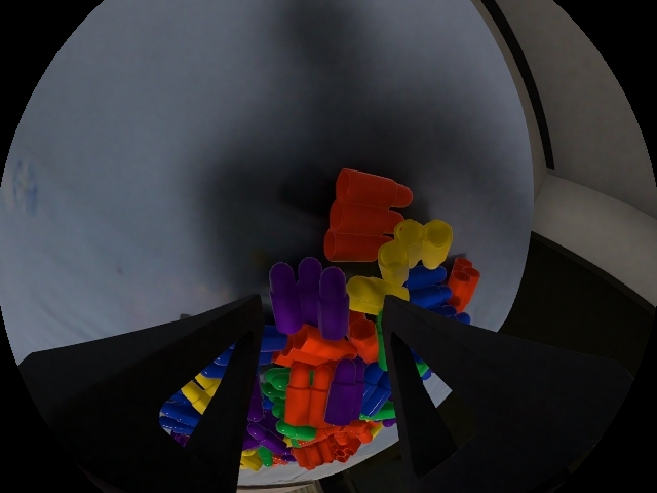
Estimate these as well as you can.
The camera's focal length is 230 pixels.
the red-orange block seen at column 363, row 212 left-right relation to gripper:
right
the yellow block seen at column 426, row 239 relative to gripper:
right by 4.8 centimeters, up by 1.9 centimeters and forward by 2.4 centimeters
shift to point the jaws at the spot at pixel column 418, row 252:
right by 4.7 centimeters and up by 1.1 centimeters
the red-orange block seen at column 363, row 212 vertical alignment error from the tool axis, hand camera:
up by 3.1 centimeters
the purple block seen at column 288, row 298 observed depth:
10.3 centimeters
